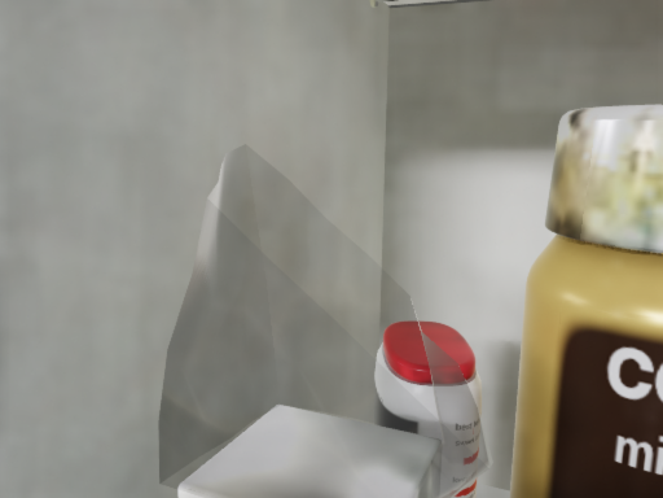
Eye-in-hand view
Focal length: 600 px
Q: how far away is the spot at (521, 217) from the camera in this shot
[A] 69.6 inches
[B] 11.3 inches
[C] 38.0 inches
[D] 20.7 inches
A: [B] 11.3 inches
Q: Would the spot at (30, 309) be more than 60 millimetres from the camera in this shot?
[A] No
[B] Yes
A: [B] Yes
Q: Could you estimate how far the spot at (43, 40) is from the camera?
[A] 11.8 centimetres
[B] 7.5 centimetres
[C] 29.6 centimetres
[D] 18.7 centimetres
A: [A] 11.8 centimetres
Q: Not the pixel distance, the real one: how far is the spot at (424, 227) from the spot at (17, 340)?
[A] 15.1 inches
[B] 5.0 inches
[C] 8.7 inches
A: [C] 8.7 inches
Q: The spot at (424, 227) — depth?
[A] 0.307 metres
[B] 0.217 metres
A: [A] 0.307 metres
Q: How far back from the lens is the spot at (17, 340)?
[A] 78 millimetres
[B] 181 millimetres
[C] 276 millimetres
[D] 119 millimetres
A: [D] 119 millimetres
